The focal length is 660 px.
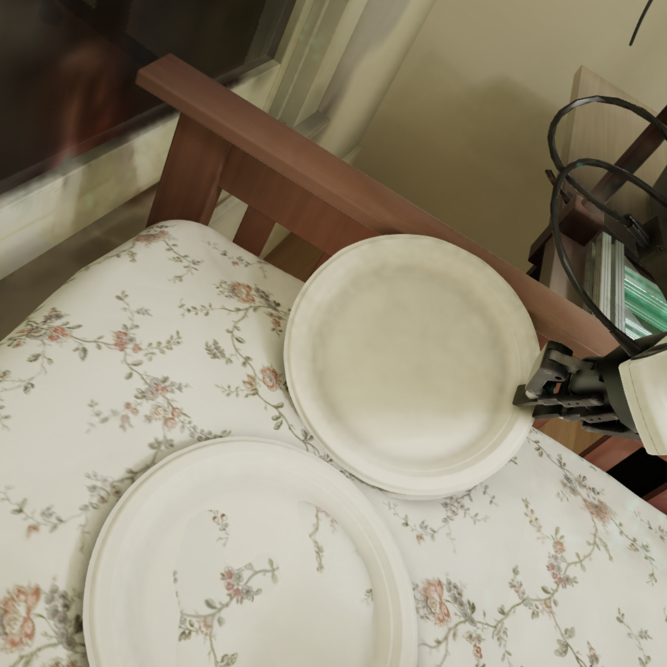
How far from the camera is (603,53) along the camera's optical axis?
184.7 centimetres

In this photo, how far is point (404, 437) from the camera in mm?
622

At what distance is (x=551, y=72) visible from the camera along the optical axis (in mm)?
1928

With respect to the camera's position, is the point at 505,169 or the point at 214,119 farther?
the point at 505,169

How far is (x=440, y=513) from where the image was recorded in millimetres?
615

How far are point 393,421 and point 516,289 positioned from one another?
201 mm

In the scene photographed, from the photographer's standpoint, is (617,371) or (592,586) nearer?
(617,371)

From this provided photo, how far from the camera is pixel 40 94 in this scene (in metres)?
0.697

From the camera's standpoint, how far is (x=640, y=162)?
91.7cm

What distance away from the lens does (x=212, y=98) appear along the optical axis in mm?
678

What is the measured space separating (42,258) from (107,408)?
44.5 cm

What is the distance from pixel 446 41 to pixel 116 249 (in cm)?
165.7

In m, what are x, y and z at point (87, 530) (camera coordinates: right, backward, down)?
(-0.169, -0.453, 0.135)

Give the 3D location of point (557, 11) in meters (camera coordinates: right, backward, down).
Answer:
(0.628, -1.835, -0.902)

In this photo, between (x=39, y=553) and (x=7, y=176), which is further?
(x=7, y=176)

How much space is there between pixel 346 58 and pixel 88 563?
4.211 feet

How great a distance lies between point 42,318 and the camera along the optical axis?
0.559 m
